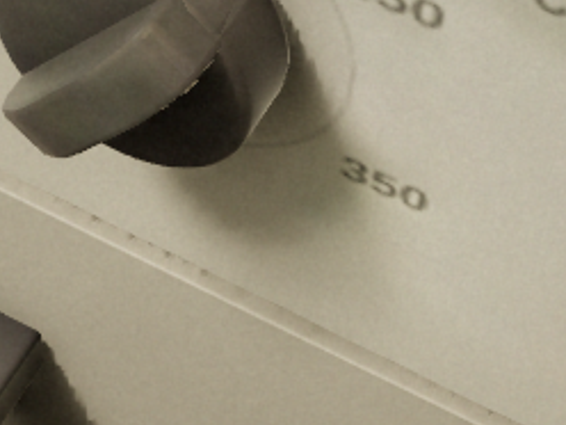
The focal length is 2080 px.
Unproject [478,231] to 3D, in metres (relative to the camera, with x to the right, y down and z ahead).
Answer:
(0.026, 0.003, 0.281)

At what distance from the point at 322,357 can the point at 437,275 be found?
0.036 meters

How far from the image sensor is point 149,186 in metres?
0.313

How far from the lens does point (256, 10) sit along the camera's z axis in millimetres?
260

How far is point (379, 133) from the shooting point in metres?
0.275

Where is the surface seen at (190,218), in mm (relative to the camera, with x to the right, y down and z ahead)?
(-14, 1, 314)

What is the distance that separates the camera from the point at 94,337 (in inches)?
13.96

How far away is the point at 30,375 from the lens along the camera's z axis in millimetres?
369

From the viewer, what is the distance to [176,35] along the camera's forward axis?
0.827 feet

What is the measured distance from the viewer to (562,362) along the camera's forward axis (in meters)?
0.294

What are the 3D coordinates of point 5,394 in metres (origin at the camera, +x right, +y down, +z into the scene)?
(-0.048, 0.031, 0.360)

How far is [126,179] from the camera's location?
31.4 cm

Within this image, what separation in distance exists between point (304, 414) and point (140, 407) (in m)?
0.039

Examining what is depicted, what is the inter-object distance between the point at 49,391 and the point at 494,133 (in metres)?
0.142

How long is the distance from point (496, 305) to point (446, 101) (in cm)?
4.0

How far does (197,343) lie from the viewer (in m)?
0.339
